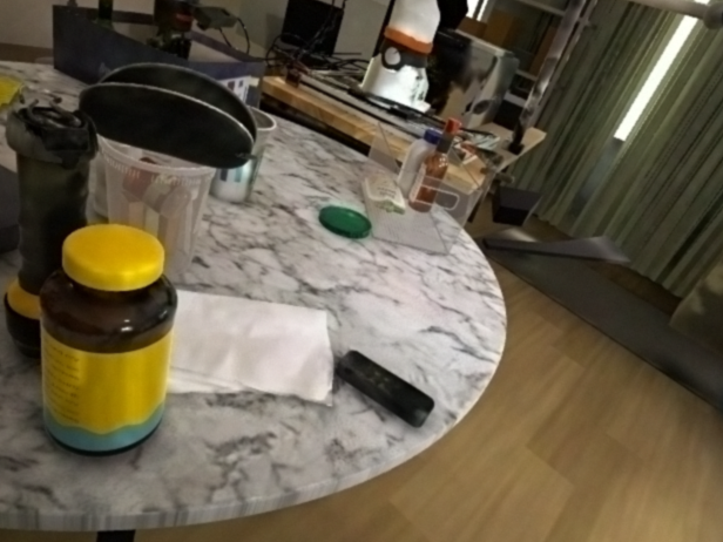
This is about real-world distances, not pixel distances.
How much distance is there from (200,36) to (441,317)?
0.922m

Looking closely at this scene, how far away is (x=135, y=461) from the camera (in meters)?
0.363

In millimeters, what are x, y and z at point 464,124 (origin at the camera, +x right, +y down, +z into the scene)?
(319, -452, 1534)

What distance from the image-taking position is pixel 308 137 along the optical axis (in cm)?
114.6

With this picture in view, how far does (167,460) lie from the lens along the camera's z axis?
0.372 m

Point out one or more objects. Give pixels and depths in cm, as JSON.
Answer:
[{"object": "black oblong box", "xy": [389, 390], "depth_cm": 48.6}, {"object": "yellow capped supplement bottle", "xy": [90, 398], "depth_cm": 32.0}, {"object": "white paper", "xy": [269, 358], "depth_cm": 49.1}, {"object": "clear plastic bin", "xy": [393, 211], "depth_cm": 78.2}, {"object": "green lid", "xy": [348, 221], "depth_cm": 81.0}, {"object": "black glasses case", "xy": [149, 110], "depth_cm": 43.8}]

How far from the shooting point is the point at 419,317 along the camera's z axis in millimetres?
651

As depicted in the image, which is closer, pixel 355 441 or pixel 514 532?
pixel 355 441

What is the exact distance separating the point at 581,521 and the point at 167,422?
1428mm

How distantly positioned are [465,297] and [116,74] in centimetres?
52.2

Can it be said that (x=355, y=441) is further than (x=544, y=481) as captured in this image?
No

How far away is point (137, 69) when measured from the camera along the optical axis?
50.0 cm

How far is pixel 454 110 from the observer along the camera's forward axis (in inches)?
60.38

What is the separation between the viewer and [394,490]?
1.303 meters

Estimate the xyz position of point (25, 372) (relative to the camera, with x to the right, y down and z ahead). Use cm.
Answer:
(-27.1, 8.2, 39.8)

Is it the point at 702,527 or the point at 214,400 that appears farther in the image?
the point at 702,527

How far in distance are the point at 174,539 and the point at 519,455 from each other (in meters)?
1.047

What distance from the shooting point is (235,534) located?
3.543ft
